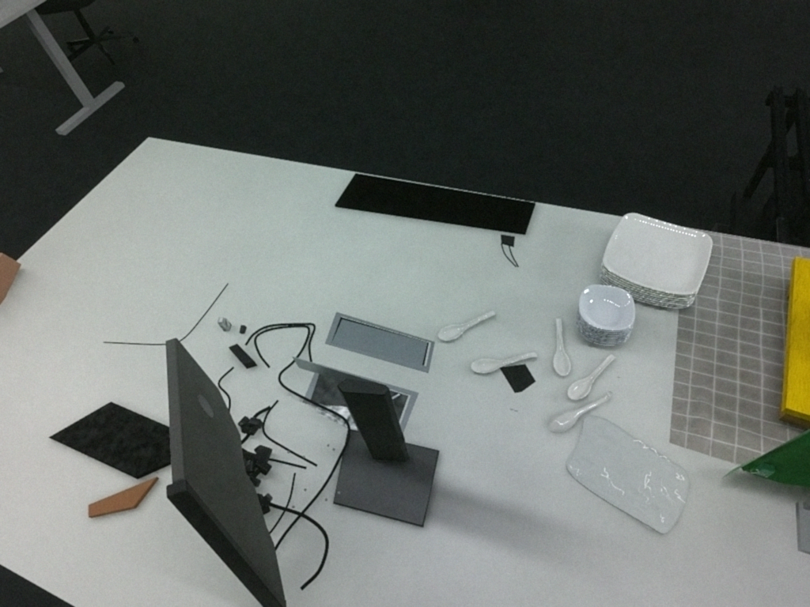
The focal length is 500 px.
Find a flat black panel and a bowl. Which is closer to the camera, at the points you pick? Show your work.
Flat black panel: at (410, 203), depth ≈ 159.5 cm
Bowl: at (600, 302), depth ≈ 121.9 cm
Compare the depths: 121.9 < 159.5
Closer: bowl
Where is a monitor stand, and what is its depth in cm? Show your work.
Position in the image: (376, 488)
Edge pixels: (348, 444), (437, 463)
Span in pixels = √((437 − 348)² + (463 − 444)²) = 91 px
True span ≈ 20.7 cm
Distance from the camera = focal length × true span / span in pixels = 500 × 20.7 / 91 = 113.7 cm
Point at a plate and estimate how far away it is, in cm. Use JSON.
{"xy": [672, 265], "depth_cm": 127.0}
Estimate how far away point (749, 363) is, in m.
1.155
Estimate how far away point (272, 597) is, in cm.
90.6
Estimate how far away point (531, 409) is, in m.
1.150
